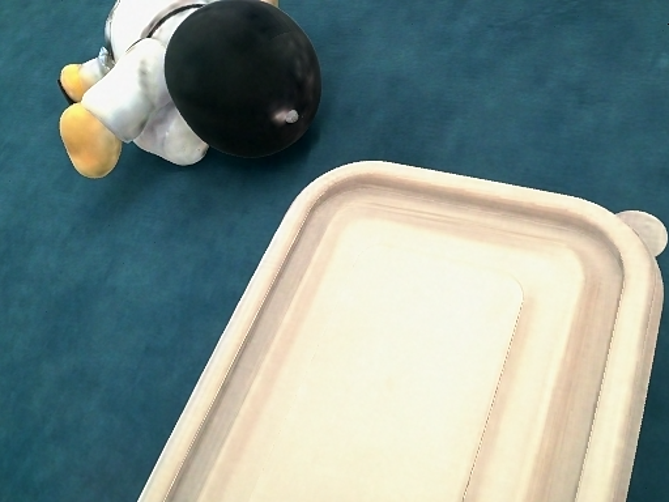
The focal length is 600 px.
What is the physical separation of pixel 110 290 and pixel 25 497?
10.0cm

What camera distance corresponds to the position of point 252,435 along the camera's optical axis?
0.594 feet

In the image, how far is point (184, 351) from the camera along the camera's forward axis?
27.5 cm

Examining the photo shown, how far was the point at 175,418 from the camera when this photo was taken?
25.8 cm

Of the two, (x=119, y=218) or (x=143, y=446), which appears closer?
(x=143, y=446)

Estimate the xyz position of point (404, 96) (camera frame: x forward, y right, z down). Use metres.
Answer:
(0.322, 0.038, -0.083)

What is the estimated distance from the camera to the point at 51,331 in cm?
30.3

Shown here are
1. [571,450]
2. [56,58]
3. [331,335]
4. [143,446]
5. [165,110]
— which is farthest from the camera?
[56,58]

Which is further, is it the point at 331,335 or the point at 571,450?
the point at 331,335

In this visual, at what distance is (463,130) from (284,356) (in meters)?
0.163

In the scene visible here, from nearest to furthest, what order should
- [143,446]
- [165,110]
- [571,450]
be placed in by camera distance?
1. [571,450]
2. [143,446]
3. [165,110]

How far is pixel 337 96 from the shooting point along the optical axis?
1.104ft

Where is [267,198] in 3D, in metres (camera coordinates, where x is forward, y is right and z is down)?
(0.311, -0.035, -0.027)

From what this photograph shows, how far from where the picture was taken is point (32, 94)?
0.424 m

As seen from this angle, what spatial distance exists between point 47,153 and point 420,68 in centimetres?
23.9

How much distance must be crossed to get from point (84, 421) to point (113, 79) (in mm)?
163

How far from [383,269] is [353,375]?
0.120 ft

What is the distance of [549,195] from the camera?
19.6 cm

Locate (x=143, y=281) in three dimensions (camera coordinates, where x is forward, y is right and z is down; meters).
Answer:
(0.304, -0.097, 0.016)

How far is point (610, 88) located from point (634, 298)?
155 millimetres

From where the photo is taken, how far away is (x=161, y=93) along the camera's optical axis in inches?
11.89

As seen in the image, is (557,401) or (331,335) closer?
(557,401)

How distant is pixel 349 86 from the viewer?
0.338 metres
